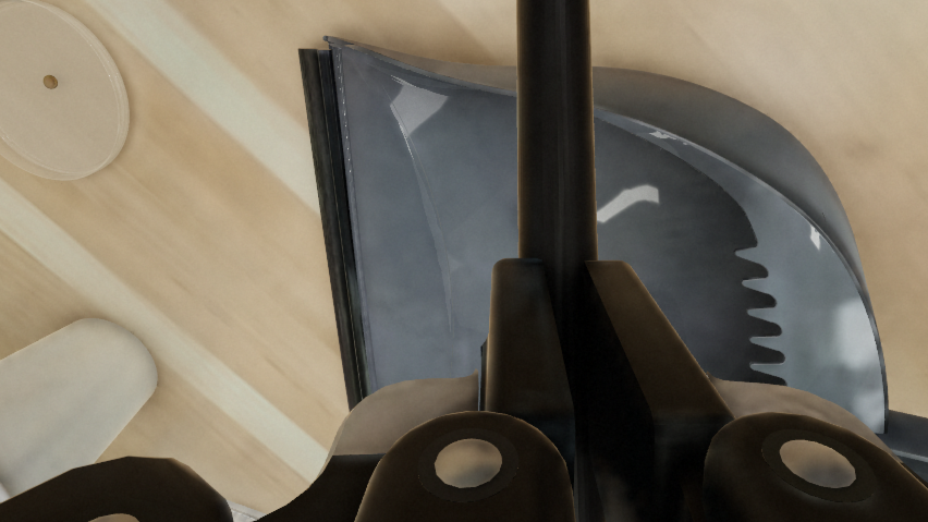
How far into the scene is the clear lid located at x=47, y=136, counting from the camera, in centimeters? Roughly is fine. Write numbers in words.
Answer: Twenty-five centimetres
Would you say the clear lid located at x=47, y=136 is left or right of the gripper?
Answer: Left
